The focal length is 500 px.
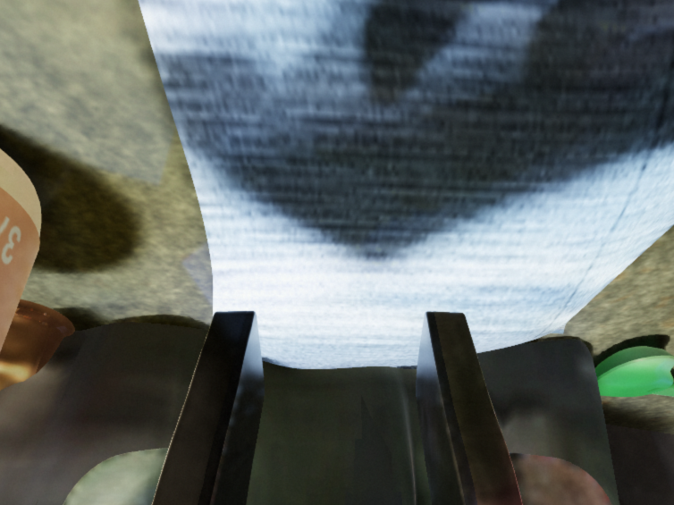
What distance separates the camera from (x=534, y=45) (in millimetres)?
114

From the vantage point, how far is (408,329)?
0.657 feet

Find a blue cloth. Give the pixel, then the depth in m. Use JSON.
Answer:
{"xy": [321, 119], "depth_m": 0.129}

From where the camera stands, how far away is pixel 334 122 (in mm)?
129

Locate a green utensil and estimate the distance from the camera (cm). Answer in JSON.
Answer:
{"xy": [643, 365], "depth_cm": 26.1}

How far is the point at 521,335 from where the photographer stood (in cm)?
20.8

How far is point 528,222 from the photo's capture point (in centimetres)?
15.8

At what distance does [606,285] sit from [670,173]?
76mm

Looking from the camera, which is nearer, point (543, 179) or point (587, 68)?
point (587, 68)

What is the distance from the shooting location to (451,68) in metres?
0.118

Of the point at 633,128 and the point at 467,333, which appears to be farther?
the point at 633,128

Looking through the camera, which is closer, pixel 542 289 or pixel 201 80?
pixel 201 80

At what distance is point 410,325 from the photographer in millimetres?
199

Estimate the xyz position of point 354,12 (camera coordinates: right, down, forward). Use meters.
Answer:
(0.004, -0.052, 0.108)

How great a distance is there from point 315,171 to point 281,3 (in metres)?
0.048

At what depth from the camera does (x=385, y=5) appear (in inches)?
4.21

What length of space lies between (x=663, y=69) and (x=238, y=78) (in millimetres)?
102

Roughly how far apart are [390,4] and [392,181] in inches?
2.01

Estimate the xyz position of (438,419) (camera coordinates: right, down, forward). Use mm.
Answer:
(15, 24, 73)
